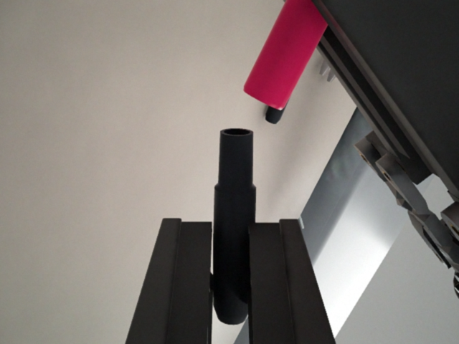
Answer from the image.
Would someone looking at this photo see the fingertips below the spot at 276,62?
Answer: yes
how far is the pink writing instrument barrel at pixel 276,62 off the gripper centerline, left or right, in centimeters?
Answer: 1.0 centimeters to the right
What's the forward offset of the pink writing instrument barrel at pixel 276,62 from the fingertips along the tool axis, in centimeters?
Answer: 1.2 centimeters
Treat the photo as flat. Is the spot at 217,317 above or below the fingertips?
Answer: below
